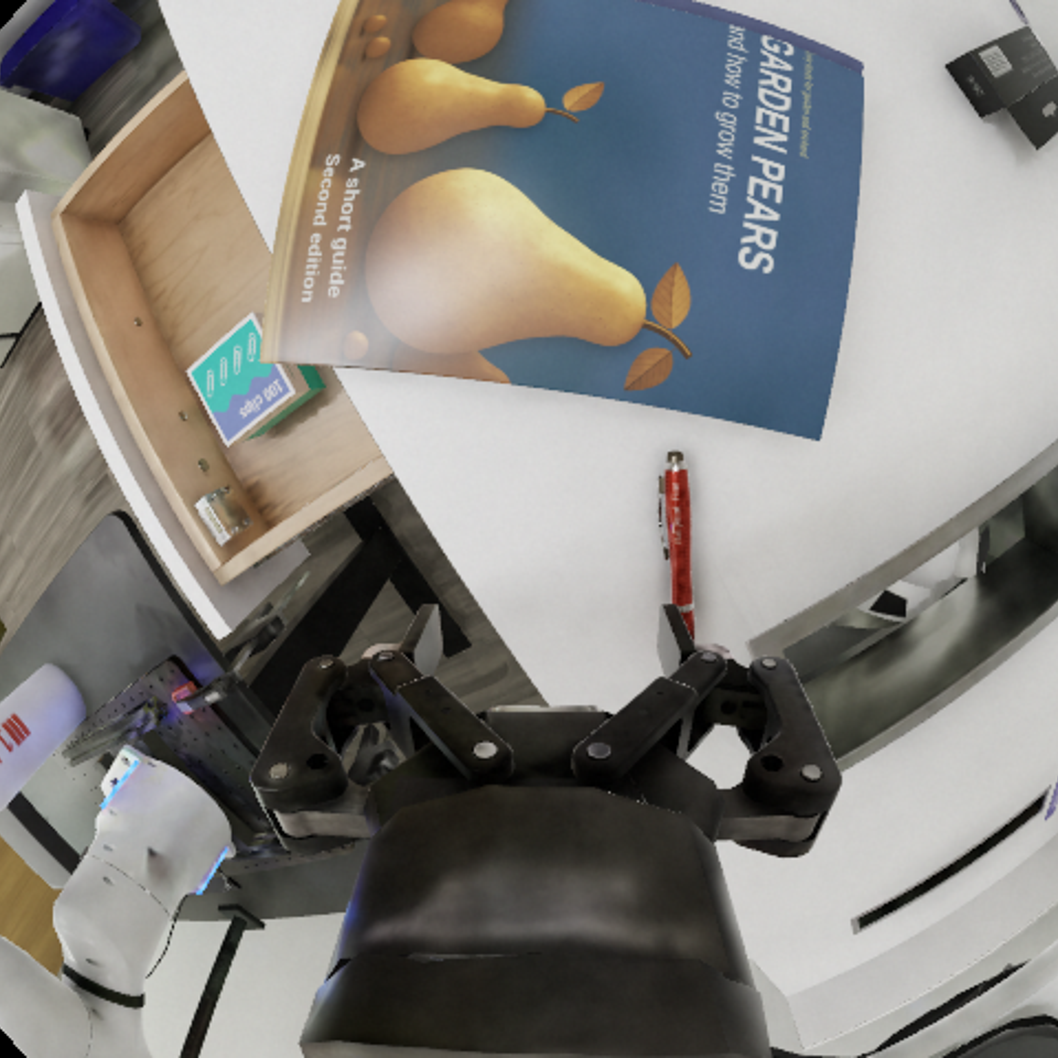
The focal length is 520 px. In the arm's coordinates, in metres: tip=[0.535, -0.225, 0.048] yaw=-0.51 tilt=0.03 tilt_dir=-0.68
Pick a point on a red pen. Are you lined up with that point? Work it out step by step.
Red pen: pixel (677, 521)
Spot straight below the gripper: (548, 564)
Offset right in the image ≈ 0.061 m
Offset up in the image ≈ 0.026 m
Image right, in the arm's axes = (cos(yaw), sin(yaw)) = (cos(-0.51), sin(-0.51)) = (0.873, -0.488)
Image up, in the arm's axes = (-sin(yaw), cos(yaw)) = (0.488, 0.873)
Move = offset right * image right + offset up * image up = 0.061 * (0.873, -0.488) + 0.026 * (0.488, 0.873) = (0.066, -0.007) m
Target = tip + move = (0.535, -0.225) + (0.066, -0.007) = (0.601, -0.232) m
Distance to move = sqrt(0.066^2 + (-0.007)^2) = 0.066 m
Lined up (within 0.02 m)? 0.066 >= 0.02, so no
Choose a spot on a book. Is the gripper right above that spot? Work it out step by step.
Book: pixel (569, 175)
Spot straight below the gripper: (548, 564)
Offset right in the image ≈ 0.008 m
Offset up in the image ≈ 0.173 m
Image right, in the arm's axes = (cos(yaw), sin(yaw)) = (cos(-0.51), sin(-0.51)) = (0.873, -0.488)
Image up, in the arm's axes = (-sin(yaw), cos(yaw)) = (0.488, 0.873)
Move = offset right * image right + offset up * image up = 0.008 * (0.873, -0.488) + 0.173 * (0.488, 0.873) = (0.091, 0.147) m
Target = tip + move = (0.535, -0.225) + (0.091, 0.147) = (0.626, -0.078) m
Distance to move = sqrt(0.091^2 + 0.147^2) = 0.173 m
Lined up (within 0.02 m)? 0.173 >= 0.02, so no
